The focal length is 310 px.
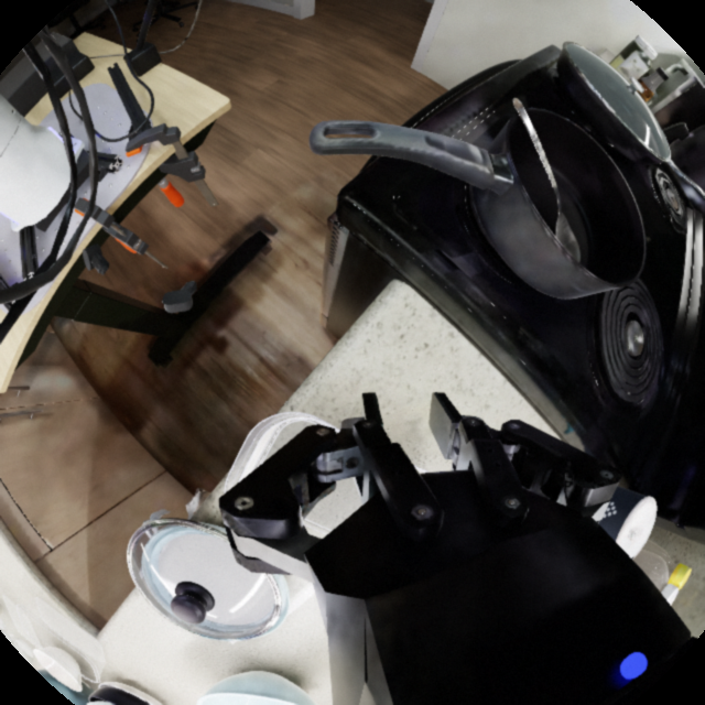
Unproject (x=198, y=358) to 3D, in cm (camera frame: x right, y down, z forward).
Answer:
(-60.1, 2.4, 110.9)

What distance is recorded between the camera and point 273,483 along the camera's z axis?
0.279 feet

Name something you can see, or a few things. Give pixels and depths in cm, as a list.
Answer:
- dark pan (599, 118): 28.4 cm
- glass lid (217, 587): 24.4 cm
- cabinet door (72, 461): 58.6 cm
- metal spoon (562, 236): 27.2 cm
- dark saucepan (610, 253): 25.5 cm

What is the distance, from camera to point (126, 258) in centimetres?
108.5

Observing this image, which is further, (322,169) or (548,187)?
(322,169)

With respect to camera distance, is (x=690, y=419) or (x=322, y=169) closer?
(x=690, y=419)

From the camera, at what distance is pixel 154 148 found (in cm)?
34.3

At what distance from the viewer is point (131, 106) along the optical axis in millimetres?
313

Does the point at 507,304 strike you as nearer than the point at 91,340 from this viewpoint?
Yes

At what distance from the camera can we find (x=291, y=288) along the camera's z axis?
116.4 cm

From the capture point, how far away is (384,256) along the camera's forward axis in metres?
0.300

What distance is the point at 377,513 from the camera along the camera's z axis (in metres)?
0.079

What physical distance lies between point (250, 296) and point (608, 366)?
1.136 metres

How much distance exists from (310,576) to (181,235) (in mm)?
1397

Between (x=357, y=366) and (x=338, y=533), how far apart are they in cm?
24.1

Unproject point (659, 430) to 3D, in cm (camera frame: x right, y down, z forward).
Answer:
(47.2, 11.9, 29.7)

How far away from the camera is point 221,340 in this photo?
1123 mm

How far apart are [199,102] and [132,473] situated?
41.04 inches
